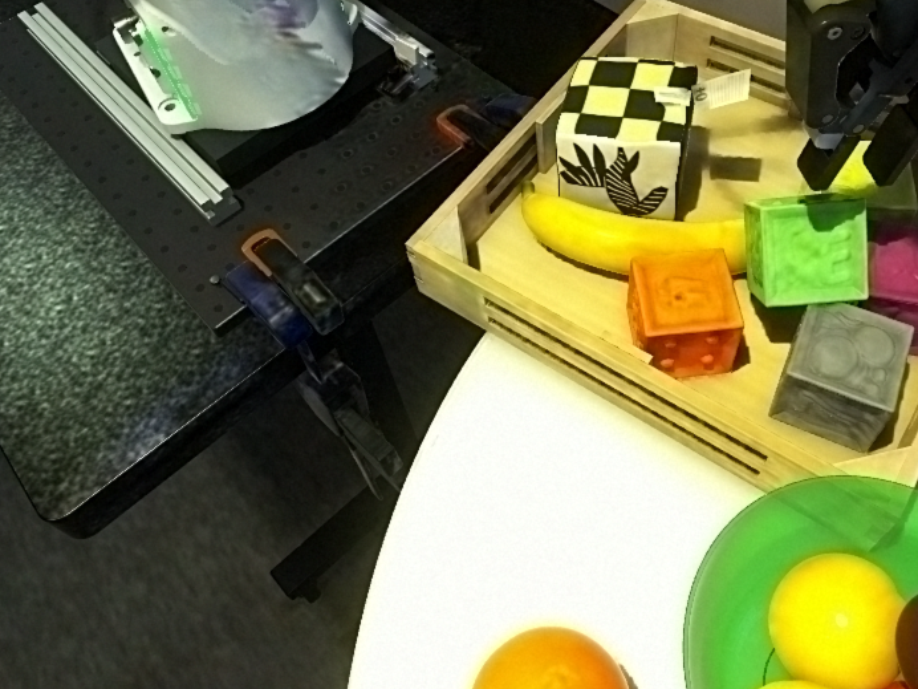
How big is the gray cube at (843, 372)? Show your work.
Actual size ~ 7.5 cm
Endpoints: (822, 437), (865, 309)
Size in pixels = sqrt((865 - 822)**2 + (437 - 309)**2) = 135 px
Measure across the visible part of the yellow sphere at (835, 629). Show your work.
Actual size ~ 5.6 cm
Endpoints: (831, 687), (841, 553)
Size in pixels = sqrt((841 - 831)**2 + (687 - 553)**2) = 134 px
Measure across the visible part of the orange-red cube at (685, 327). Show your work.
Actual size ~ 7.4 cm
Endpoints: (678, 252), (691, 376)
Size in pixels = sqrt((691 - 678)**2 + (376 - 252)**2) = 125 px
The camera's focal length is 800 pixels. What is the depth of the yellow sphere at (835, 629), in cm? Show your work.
Distance = focal length * actual size / size in pixels = 800 * 5.6 / 134 = 33.4 cm
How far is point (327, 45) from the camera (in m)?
0.608
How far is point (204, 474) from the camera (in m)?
1.612
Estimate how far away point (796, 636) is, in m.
0.346
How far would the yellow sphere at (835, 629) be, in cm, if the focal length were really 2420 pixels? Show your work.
Distance = focal length * actual size / size in pixels = 2420 * 5.6 / 134 = 101.1 cm
